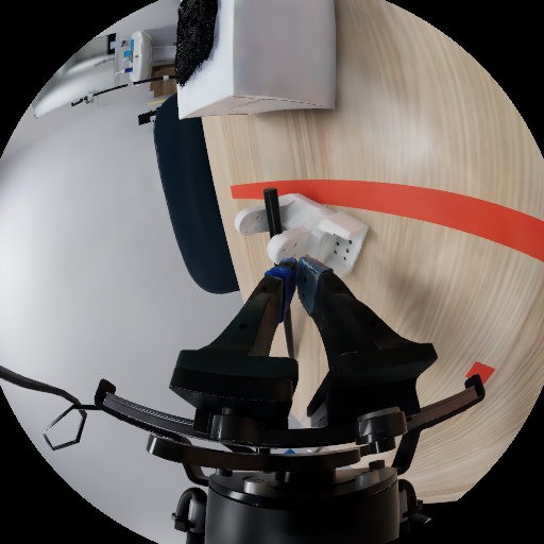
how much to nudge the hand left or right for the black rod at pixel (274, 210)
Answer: left by 1.4 cm
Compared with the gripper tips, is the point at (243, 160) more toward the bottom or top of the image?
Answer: top
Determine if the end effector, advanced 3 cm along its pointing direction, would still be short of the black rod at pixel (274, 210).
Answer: yes
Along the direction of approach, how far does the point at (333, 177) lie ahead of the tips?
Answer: 5.2 cm
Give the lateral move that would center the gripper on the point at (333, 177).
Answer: right by 2.9 cm
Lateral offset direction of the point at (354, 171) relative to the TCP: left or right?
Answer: right
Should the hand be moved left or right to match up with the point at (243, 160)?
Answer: left
